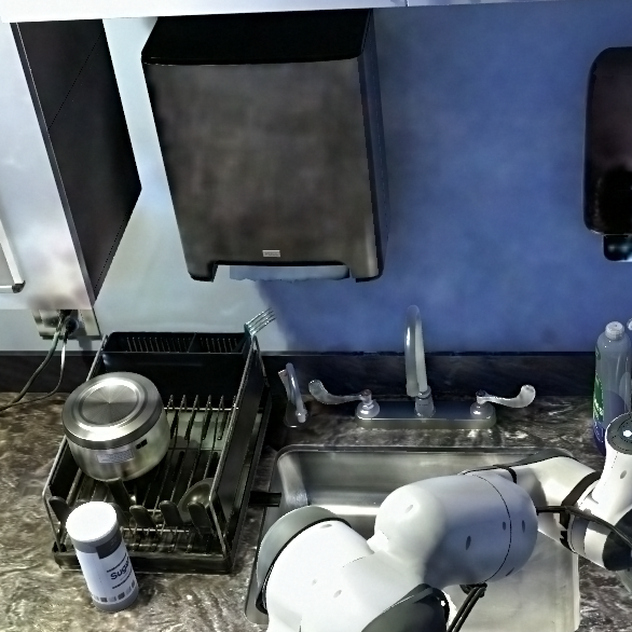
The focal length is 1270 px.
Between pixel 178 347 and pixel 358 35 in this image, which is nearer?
pixel 358 35

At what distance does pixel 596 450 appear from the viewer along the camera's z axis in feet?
7.143

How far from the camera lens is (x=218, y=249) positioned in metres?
1.922

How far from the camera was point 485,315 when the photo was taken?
7.230 feet

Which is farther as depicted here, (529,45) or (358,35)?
(529,45)

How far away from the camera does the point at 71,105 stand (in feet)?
5.913

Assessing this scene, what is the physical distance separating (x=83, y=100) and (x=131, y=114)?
0.615ft

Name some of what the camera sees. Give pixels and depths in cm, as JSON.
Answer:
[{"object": "faucet", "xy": [468, 417], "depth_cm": 224.2}, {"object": "sugar canister", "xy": [121, 593], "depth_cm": 200.8}, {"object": "steel pot", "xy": [104, 409], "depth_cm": 205.9}]

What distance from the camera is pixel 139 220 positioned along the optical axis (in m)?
2.167

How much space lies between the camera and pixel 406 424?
2.264 m

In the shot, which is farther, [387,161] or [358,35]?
[387,161]

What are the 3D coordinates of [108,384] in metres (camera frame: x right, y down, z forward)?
(-0.343, 0.113, 2.103)

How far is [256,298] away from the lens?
2246mm

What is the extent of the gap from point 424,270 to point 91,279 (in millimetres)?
586

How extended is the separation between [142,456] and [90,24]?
68.3 centimetres

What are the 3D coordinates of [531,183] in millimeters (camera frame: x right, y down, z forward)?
(343, -211, 2017)

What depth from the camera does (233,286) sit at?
2235 mm

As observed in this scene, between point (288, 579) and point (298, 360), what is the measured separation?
3.650ft
